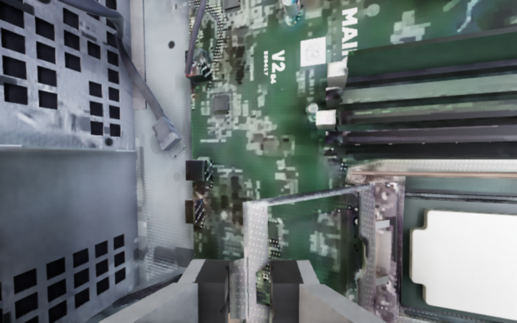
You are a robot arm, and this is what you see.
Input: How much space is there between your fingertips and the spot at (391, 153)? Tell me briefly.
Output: 8.3cm.
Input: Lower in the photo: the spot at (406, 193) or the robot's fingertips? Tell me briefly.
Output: In the photo, the robot's fingertips appear lower than the spot at (406, 193).
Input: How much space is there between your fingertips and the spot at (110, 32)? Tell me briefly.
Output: 17.9cm.
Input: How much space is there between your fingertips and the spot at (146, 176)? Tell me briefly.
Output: 12.1cm.
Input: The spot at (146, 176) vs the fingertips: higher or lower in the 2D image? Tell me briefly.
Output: In the 2D image, the spot at (146, 176) appears higher than the fingertips.
